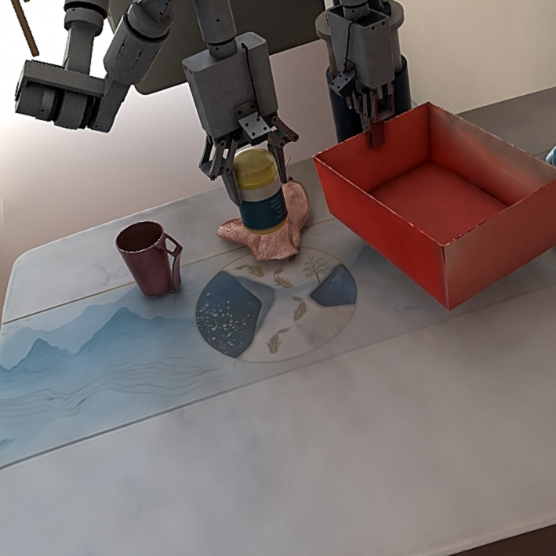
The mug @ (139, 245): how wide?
0.09 m, roughly.
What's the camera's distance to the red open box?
1.19 m from the camera.
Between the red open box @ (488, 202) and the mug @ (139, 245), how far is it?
Approximately 0.53 m.
